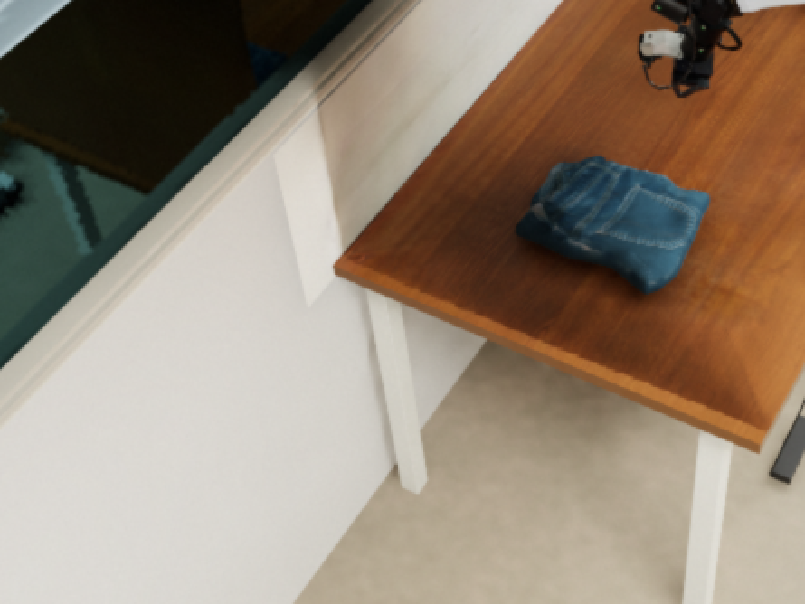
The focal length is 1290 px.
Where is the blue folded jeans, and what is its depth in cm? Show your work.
Pixel: (652, 254)
Edge pixels: (542, 182), (689, 249)
Apparent size = sqrt((689 - 542)^2 + (249 - 182)^2) = 162 px
Actual size ≈ 30.1 cm
Distance from the camera = focal length * actual size / apparent size = 1290 * 30.1 / 162 = 239.7 cm
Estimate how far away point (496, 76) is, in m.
2.69
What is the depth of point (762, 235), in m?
2.27
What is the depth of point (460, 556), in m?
2.73
